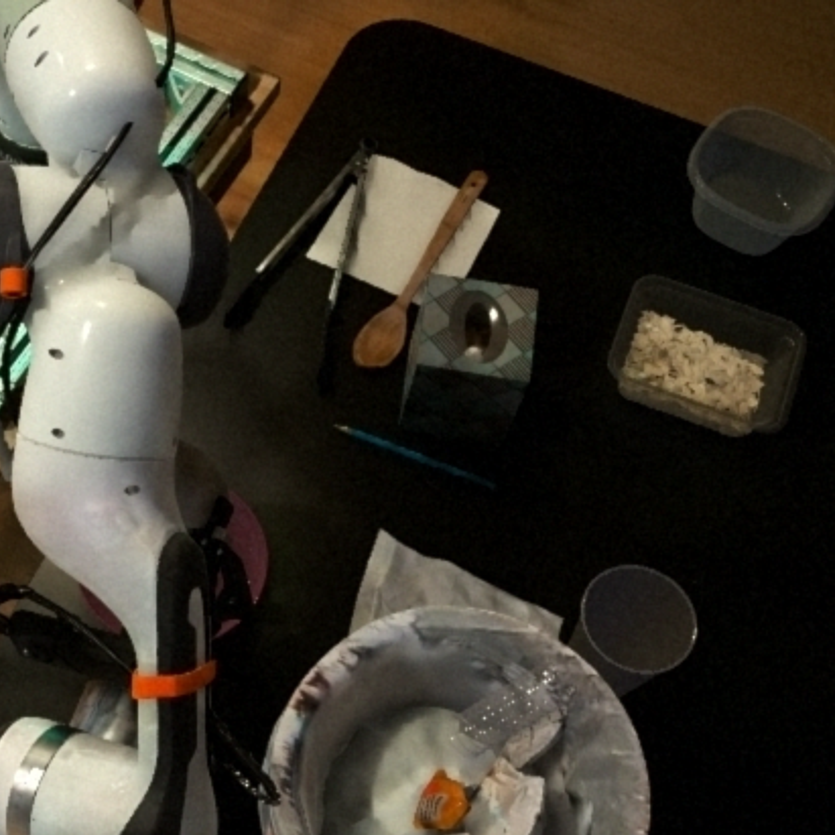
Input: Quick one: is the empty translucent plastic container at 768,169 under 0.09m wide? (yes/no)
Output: no
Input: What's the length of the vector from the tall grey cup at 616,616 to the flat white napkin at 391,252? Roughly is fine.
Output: 0.5m
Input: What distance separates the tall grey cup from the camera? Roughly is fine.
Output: 1.3m
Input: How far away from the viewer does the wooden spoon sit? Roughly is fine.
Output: 1.5m
